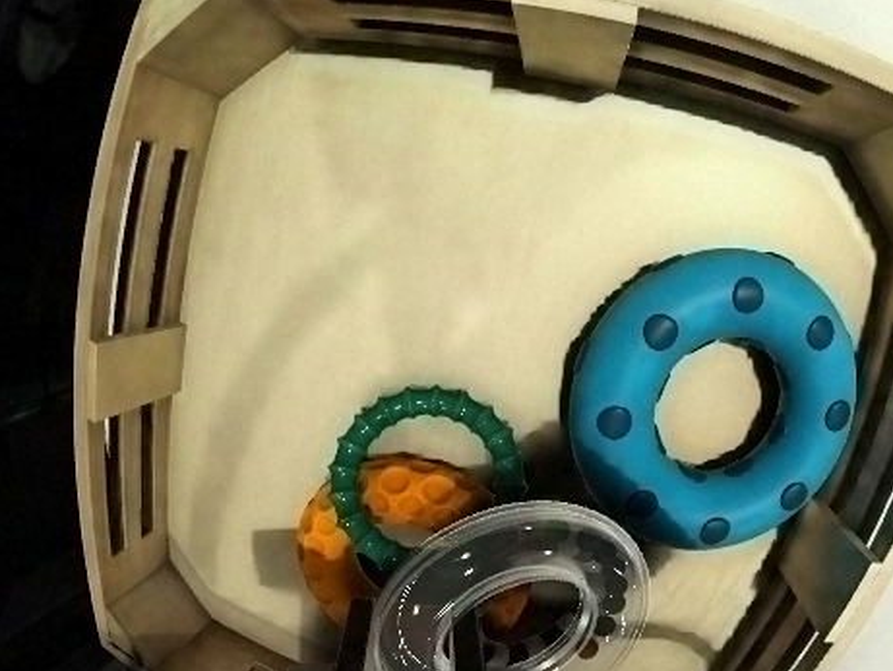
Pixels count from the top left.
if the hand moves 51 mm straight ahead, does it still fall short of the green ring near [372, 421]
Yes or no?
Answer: No.
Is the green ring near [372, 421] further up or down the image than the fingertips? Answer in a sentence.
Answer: In the image, the green ring near [372, 421] appears further up.
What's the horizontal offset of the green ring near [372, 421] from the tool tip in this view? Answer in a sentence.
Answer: The left-right offset of the green ring near [372, 421] with respect to the end effector is 0.5 in left.
